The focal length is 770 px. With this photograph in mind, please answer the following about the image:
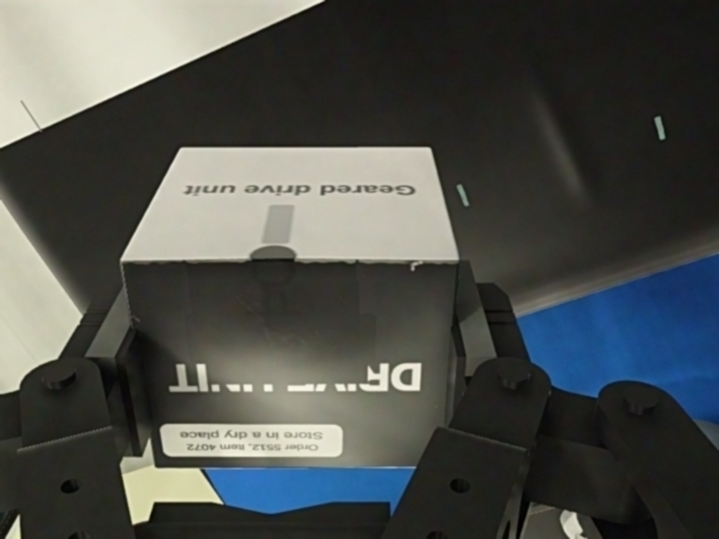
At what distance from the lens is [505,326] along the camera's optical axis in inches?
5.63

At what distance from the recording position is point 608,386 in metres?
0.119

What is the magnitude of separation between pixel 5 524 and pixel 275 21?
1.193 meters

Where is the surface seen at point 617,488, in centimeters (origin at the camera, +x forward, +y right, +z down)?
(11.7, 3.9, 3.3)

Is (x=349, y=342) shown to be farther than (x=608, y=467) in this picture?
Yes

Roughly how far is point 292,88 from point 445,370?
0.841 feet

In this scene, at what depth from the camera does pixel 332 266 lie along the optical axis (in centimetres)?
13.0

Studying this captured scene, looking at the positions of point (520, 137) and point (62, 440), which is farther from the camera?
point (520, 137)

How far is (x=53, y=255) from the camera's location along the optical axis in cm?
42.2

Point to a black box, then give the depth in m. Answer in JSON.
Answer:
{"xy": [264, 243], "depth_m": 0.134}

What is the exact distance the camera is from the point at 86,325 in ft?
0.470

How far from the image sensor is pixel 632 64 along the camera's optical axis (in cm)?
35.5

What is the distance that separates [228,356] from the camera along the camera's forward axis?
0.454 ft

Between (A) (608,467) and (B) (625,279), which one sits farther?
(B) (625,279)

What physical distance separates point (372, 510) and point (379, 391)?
4.4 centimetres

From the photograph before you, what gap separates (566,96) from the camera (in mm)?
364

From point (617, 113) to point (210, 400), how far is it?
0.941ft

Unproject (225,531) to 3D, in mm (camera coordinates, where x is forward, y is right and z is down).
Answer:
(96, -17, 32)
